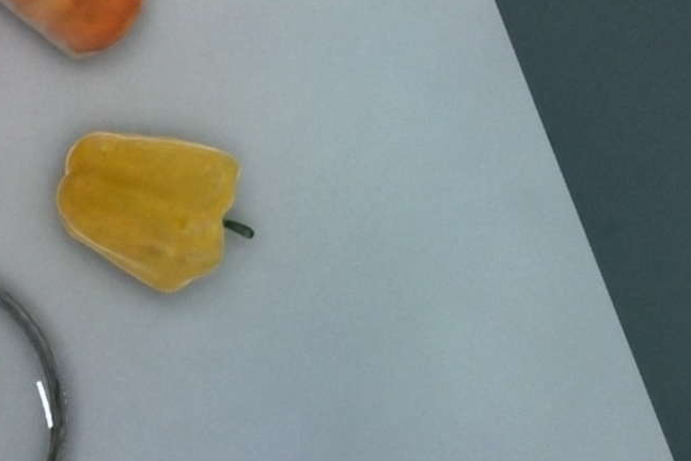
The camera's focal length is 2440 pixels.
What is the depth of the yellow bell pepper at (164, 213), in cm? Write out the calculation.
Real size ≈ 10.5 cm
Edges: (57, 189), (254, 234)
Size in the image = √((254 − 57)² + (234 − 189)²) = 202 px
Distance from the camera = focal length × real size ÷ size in the image = 2440 × 10.5 ÷ 202 = 126.8 cm
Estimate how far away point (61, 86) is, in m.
1.292
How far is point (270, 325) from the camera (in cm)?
130.3
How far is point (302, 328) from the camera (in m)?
1.308
